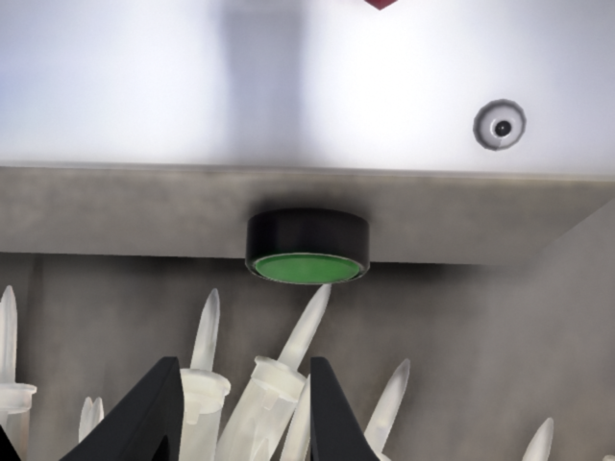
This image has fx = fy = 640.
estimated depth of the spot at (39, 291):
8.0 inches
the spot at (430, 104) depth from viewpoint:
4.5 inches
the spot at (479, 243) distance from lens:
6.4 inches
